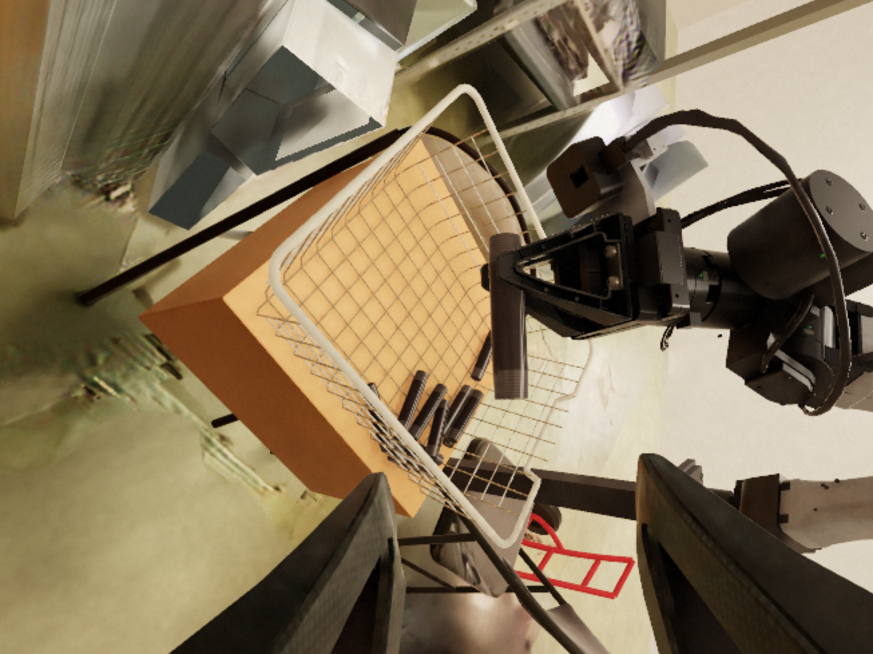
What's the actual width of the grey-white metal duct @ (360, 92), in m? 0.204 m
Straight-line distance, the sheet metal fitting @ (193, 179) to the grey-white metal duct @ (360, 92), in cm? 71.0 cm
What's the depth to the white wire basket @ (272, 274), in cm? 42.2 cm
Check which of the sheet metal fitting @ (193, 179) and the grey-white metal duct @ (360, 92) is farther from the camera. the sheet metal fitting
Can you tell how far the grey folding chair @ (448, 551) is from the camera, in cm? 126.0 cm
